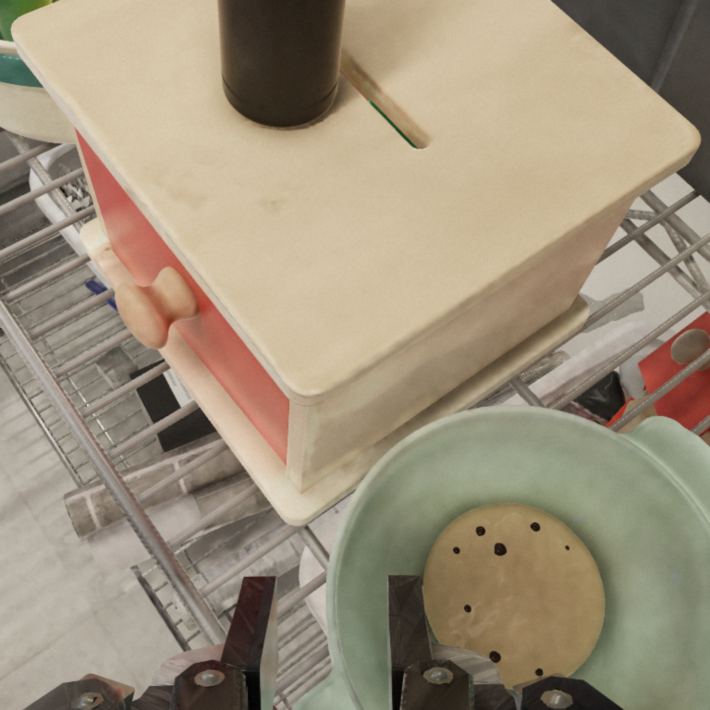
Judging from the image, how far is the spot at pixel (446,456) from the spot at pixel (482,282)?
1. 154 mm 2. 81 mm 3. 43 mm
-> 2
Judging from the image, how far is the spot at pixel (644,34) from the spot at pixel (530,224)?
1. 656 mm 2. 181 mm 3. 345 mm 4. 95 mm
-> 2
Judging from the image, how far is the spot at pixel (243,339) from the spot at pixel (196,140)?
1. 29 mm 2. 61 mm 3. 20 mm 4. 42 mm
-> 2
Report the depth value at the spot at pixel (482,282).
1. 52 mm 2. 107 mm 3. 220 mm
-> 3
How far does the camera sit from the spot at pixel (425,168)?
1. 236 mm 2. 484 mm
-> 1
